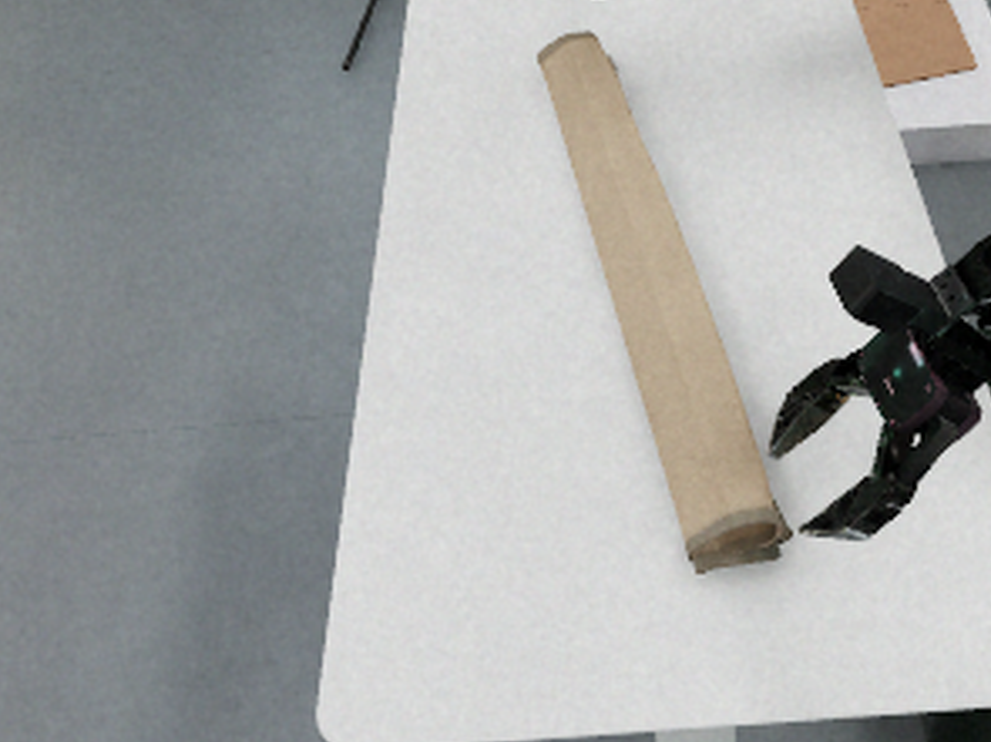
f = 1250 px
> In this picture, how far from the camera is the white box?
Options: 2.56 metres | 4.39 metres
2.56 metres
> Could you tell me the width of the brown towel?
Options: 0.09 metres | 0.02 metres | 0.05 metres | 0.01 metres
0.09 metres
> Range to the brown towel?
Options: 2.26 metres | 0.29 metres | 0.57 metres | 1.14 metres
1.14 metres
